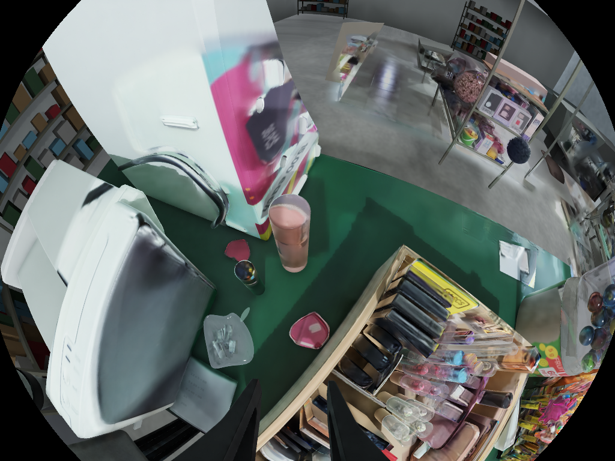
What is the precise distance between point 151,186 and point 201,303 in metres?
0.215

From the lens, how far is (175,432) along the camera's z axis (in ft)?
1.554

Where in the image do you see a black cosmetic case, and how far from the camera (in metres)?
[371,353], 0.186 metres

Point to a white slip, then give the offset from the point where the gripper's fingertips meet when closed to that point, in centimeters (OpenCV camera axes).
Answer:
(517, 261), offset (41.4, -2.0, 19.8)

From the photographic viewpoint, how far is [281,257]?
250mm

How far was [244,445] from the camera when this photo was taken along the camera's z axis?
66mm

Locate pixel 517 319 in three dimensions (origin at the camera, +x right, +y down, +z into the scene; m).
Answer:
(0.367, 0.156, 0.242)

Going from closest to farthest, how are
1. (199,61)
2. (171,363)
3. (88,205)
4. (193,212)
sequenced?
(199,61) → (88,205) → (171,363) → (193,212)

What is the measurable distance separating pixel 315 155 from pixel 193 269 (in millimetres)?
269

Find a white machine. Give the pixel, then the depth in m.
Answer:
[66, 272], 0.106 m

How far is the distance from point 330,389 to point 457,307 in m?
0.161

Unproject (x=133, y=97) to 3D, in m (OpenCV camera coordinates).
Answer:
(-0.152, -0.116, 0.127)

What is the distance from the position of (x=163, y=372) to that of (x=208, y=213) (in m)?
0.222

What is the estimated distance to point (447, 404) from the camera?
0.524 feet

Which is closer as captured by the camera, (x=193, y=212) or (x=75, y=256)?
(x=75, y=256)

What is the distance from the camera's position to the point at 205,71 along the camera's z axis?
0.097 m

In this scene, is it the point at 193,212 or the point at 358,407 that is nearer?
the point at 358,407

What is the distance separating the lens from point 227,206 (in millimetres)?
255

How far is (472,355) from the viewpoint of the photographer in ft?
0.519

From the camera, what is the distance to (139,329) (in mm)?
135
